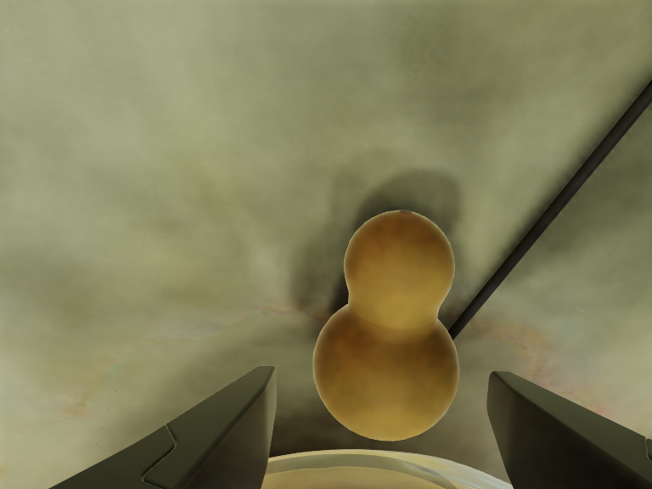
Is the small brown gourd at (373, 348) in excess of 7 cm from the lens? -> yes
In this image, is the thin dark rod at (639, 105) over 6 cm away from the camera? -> yes
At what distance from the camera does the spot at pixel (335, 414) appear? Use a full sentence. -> Judging by eye, the spot at pixel (335, 414) is 10.0 cm from the camera.
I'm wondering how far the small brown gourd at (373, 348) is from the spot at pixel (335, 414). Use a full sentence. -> The small brown gourd at (373, 348) lies at a distance from the spot at pixel (335, 414) of about 1.9 cm.
